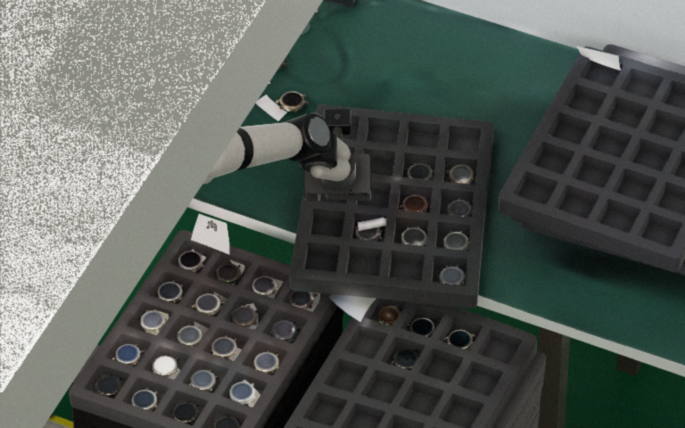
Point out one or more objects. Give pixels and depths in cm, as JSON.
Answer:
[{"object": "loose watch", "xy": [293, 97], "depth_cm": 466.4}]

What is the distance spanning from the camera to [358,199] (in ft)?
14.26

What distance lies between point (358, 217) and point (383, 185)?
0.08 metres

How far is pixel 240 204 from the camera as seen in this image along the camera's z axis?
4529mm

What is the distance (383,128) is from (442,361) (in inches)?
17.58

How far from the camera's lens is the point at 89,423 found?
4.42 metres

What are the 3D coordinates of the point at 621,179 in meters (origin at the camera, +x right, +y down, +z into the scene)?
(0.442, -0.054, 4.376)

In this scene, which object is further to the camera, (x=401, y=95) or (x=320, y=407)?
(x=401, y=95)

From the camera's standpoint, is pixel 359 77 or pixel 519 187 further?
pixel 359 77

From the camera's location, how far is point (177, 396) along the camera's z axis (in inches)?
172.78

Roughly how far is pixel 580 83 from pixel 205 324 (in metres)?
0.72

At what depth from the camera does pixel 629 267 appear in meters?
4.42

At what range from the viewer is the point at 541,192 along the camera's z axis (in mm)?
4377

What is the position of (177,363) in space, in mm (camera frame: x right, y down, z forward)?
(-265, 240, 4431)

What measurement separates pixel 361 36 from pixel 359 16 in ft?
0.16

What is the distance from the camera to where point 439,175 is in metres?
4.51

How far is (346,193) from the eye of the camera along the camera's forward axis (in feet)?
14.18
